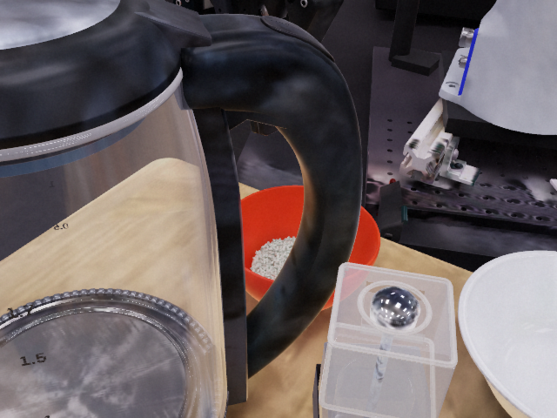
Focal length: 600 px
What depth would a depth sensor at the camera report for the clear grinder at column 376, row 354, in cm? 20.3 centimeters
For this image, is the camera closer to the surface at column 258, row 353 or not, when compared with the surface at column 224, row 4? Write 1 for yes and 0 for no. 1
I'd like the distance from the camera to the surface at column 33, row 95. Report lengths in cm. 16.2 centimeters
Range to the surface at column 372, row 40, in cm? 107.4 centimeters
